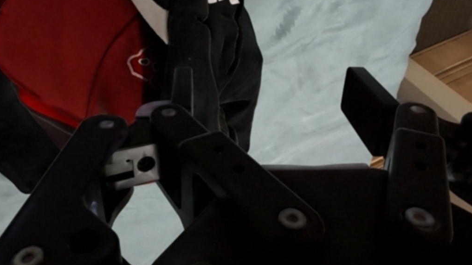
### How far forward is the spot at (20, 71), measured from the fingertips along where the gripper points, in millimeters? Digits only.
113

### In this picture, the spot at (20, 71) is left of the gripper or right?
left

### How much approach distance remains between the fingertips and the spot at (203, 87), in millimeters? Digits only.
92

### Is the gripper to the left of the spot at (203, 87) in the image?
no

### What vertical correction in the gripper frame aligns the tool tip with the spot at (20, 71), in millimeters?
down by 39

